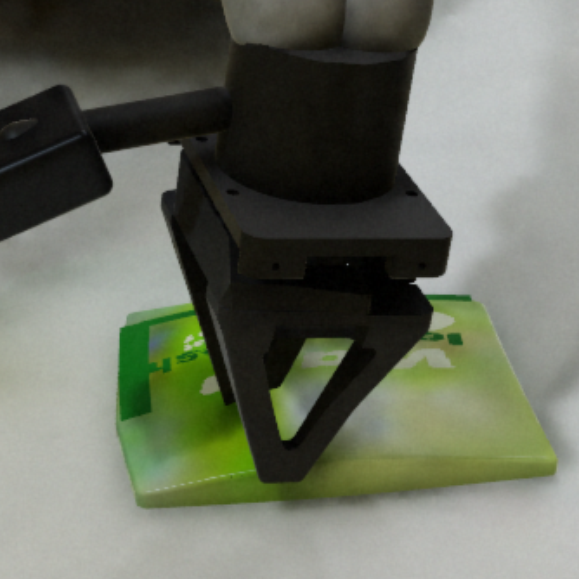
farther of the spot at <238, 129> and the spot at <456, 118>: the spot at <456, 118>
farther of the spot at <302, 99> and the spot at <174, 314>: the spot at <174, 314>
farther of the spot at <61, 73> and the spot at <7, 179>: the spot at <61, 73>
straight-line distance the spot at <174, 314> to the spot at <302, 99>: 18 centimeters
depth of the spot at <416, 550>: 62 centimeters
3D distance between the spot at <7, 179> and the spot at <456, 118>: 38 centimeters
estimated 3D distance, the spot at <61, 73> to the spot at <416, 550>: 41 centimeters
